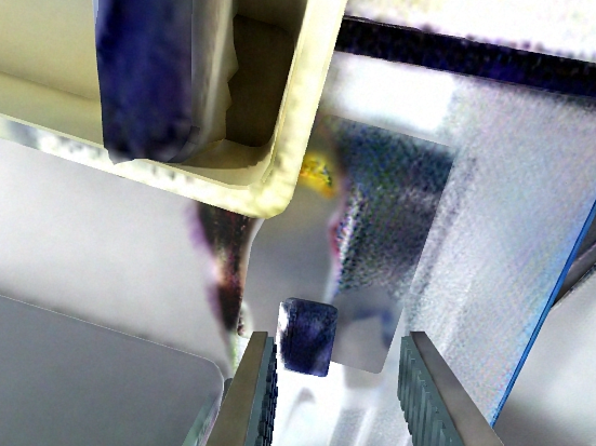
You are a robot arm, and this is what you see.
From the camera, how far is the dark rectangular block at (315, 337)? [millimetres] 169 millimetres
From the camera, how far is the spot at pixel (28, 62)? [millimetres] 160 millimetres
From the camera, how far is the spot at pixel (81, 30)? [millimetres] 153 millimetres
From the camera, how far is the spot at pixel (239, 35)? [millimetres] 145 millimetres
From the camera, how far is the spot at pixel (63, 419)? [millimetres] 125 millimetres
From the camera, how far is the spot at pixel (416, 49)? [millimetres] 140 millimetres
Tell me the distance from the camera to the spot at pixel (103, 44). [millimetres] 80 millimetres
